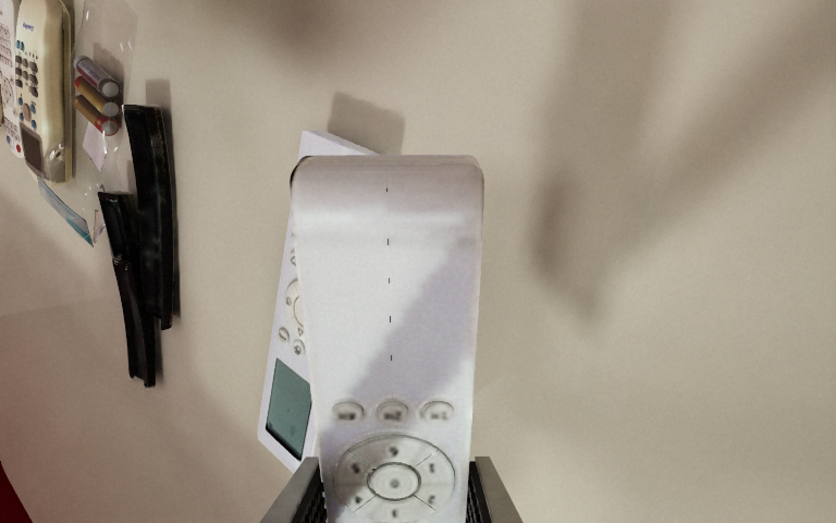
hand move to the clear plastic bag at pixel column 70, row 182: Left: 11.0 in; up: 5.0 in; forward: 11.5 in
